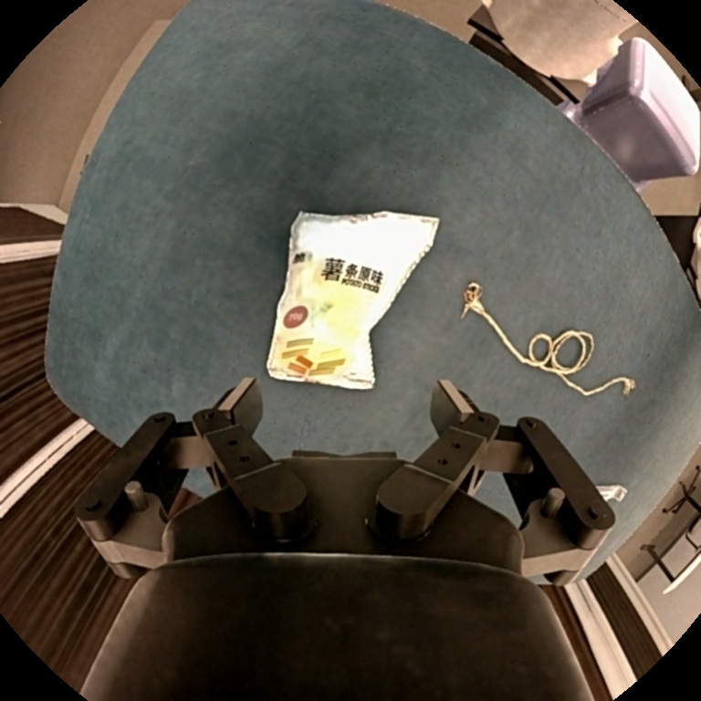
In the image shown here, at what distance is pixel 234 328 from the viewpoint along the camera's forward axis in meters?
0.303

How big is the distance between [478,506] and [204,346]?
1.041 feet

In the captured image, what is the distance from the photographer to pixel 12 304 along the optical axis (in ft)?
1.495

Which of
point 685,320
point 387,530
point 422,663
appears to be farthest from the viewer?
point 685,320

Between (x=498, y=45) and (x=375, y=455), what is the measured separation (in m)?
0.450

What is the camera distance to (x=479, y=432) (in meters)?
0.092

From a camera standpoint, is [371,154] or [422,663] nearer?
[422,663]

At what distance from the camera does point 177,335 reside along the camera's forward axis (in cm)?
30.6

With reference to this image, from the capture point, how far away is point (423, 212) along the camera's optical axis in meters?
0.268

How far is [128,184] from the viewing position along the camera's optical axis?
0.820 feet

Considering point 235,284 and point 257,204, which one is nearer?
point 257,204

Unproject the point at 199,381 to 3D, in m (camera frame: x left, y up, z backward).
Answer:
(0.177, -0.037, -0.322)

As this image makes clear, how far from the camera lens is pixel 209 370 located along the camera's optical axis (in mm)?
318

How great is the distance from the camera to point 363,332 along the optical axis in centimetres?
26.7

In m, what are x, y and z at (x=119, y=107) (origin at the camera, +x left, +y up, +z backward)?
(0.298, 0.313, -0.213)

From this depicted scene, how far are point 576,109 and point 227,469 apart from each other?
2.264ft

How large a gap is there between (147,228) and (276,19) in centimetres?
29.7
